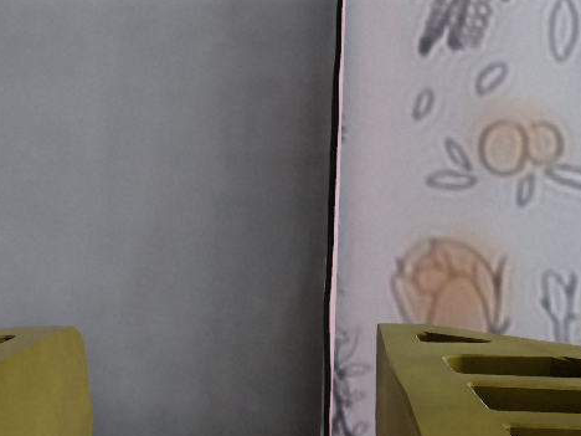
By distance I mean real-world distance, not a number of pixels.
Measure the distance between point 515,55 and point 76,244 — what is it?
7.8 centimetres

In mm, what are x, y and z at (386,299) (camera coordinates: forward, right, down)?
(148, 15, 13)

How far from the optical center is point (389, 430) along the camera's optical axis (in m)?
0.070

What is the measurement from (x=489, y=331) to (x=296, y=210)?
3.6 centimetres

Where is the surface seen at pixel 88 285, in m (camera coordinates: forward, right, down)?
(0.148, -0.031, 0.010)

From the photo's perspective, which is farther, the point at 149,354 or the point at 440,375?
the point at 149,354

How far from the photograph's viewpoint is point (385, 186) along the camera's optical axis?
5.97 inches

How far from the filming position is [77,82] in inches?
6.08

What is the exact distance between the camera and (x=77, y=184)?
0.151 metres

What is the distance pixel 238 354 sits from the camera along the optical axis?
0.477 ft

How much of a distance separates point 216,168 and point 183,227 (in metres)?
0.011

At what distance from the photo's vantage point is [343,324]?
14.8cm

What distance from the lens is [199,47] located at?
15.5 centimetres

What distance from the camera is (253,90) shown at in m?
0.153

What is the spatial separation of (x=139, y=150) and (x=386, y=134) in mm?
40

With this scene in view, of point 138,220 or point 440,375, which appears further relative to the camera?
point 138,220

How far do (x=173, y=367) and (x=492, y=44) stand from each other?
2.90 inches

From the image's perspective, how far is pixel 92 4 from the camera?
6.18 inches

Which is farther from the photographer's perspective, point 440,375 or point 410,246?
point 410,246

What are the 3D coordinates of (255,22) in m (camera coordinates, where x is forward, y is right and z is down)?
(0.155, -0.006, -0.032)

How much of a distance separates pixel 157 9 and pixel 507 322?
0.076 m
